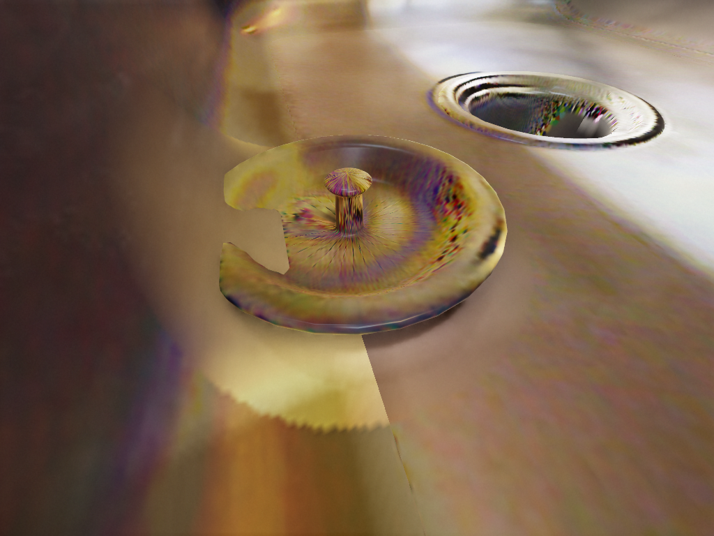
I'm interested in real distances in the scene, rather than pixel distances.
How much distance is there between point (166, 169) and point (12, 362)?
0.051 m

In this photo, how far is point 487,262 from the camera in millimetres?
64

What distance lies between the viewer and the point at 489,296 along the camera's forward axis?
0.245 feet

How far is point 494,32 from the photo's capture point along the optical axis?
0.918 feet

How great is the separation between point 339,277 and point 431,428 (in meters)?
0.038

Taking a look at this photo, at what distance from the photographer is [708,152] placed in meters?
0.125

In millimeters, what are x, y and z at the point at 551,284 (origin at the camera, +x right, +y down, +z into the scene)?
(49, 4, 78)

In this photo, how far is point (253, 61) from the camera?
0.209 meters

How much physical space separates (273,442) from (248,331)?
20 millimetres

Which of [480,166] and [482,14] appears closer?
[480,166]

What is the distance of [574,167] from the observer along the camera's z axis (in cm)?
11.9

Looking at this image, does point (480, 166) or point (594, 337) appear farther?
point (480, 166)

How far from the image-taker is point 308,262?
7.9cm

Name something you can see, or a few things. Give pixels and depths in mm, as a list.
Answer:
- sink strainer plug (359, 241): 84 mm

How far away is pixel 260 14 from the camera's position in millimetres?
280

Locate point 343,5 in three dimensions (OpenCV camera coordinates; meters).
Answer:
(-0.013, -0.255, 0.296)

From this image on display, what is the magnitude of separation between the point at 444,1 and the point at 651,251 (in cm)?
35.5

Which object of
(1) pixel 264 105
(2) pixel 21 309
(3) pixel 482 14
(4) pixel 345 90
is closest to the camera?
(2) pixel 21 309
